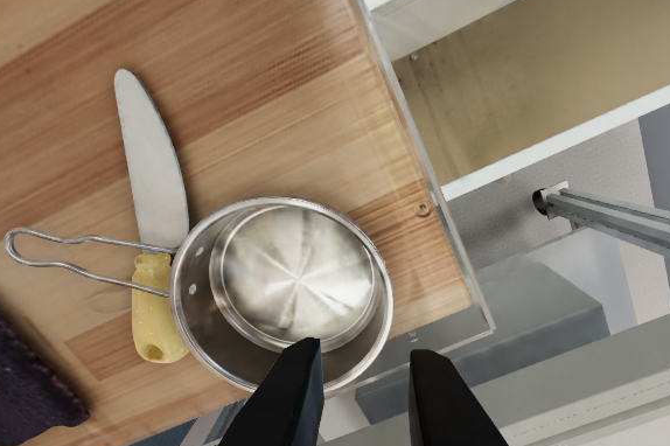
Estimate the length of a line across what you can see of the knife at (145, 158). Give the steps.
True size: about 2.3 cm
Edge pixels: (127, 162), (176, 153)
Size in pixels = sqrt((176 - 127)^2 + (162 - 153)^2) = 50 px
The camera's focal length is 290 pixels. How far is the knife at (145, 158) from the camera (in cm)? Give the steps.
Distance = focal length * true size / size in pixels = 290 * 2.3 / 50 = 13.3 cm
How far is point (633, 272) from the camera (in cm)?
72.2
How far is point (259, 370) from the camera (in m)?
0.14
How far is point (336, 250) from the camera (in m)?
0.15
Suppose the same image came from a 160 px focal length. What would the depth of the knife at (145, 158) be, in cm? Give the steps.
Distance = focal length * true size / size in pixels = 160 * 2.3 / 50 = 7.4 cm
